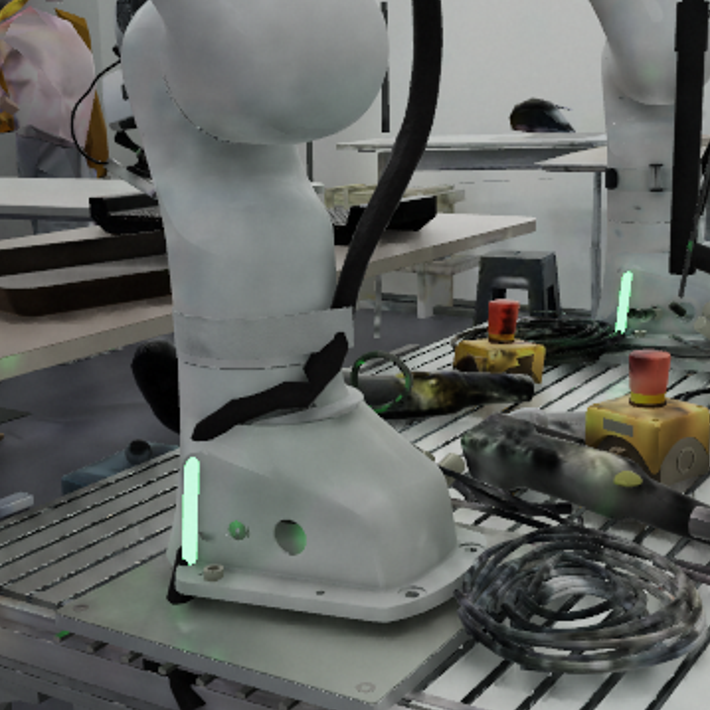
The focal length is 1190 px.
Q1. I'd like the distance from the camera to the dark tray at pixel (125, 264). I need it in cm. No need to be exact. Tell me briefly.
A1. The distance from the camera to the dark tray at pixel (125, 264) is 139 centimetres.

Q2. Which is closer to the camera if you compare point (620, 527) and point (602, 663)? Tell me briefly.
A2. Looking at point (620, 527) and point (602, 663), what sits nearer the lens is point (602, 663).

Q3. Which one is less deep in the scene, point (52, 604) or point (701, 362)? Tell me briefly.
A3. In the depth comparison of point (52, 604) and point (701, 362), the closer one is point (52, 604).

Q4. What's the depth of point (321, 252) in this frame in cm? No need to be exact. Tell me briefly.
A4. The distance from the camera to point (321, 252) is 76 centimetres.

Q5. Taking 28 centimetres as the threshold, is point (390, 685) beyond it from the camera? Reply YES or NO.
A5. YES

